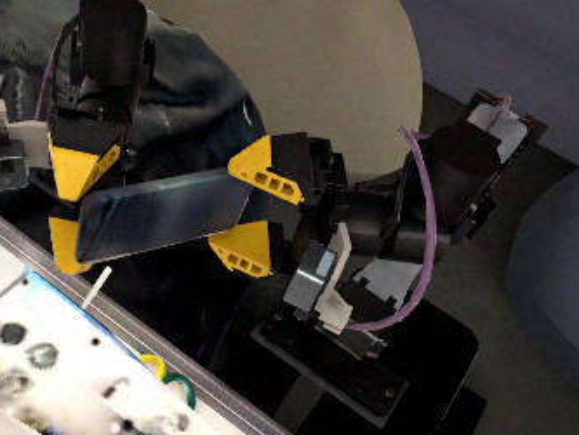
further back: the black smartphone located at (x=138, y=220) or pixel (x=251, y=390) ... Pixel (x=251, y=390)
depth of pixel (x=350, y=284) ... 2.6 feet
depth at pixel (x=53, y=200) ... 3.8 feet
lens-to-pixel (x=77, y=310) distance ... 2.0 feet
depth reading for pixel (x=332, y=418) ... 5.6 feet
